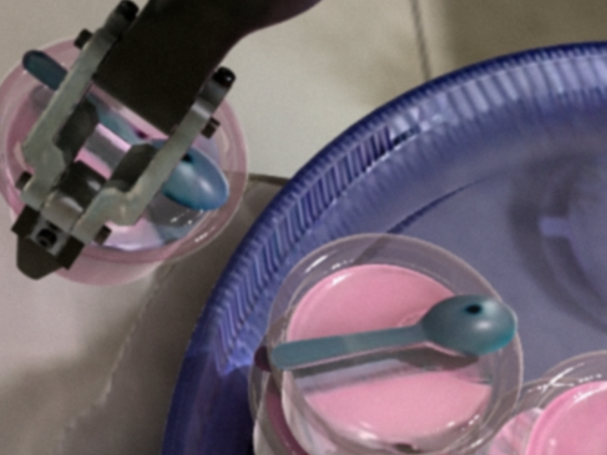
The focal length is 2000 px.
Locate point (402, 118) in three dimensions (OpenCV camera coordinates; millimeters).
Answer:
(36, -40, 738)

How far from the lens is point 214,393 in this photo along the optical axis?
678 mm

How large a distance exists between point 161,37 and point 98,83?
0.066 feet

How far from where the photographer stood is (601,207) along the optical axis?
78.4 centimetres

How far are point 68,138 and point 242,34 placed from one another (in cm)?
6.0

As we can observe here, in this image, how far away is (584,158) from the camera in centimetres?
79.2

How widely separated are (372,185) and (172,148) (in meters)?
0.236

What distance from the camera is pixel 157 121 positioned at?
19.87 inches

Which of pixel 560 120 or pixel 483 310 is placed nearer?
pixel 483 310

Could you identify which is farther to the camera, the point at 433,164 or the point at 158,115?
the point at 433,164

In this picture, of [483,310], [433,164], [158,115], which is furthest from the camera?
[433,164]

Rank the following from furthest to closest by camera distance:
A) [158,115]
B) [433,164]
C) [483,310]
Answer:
1. [433,164]
2. [483,310]
3. [158,115]

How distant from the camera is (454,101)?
75.3cm

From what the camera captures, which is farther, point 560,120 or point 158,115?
point 560,120

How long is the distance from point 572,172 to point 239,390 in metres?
0.178

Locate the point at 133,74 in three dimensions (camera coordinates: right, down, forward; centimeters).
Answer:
(-4.3, -3.8, 50.1)

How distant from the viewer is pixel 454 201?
76.5cm

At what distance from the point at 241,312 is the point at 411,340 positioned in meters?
0.098

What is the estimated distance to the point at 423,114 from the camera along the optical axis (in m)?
0.746

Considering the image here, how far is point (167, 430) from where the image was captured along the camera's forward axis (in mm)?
652

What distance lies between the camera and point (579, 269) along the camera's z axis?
30.20 inches

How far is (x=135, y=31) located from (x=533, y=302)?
29.5 centimetres

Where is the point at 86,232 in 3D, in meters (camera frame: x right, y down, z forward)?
(-0.057, 0.001, 0.527)
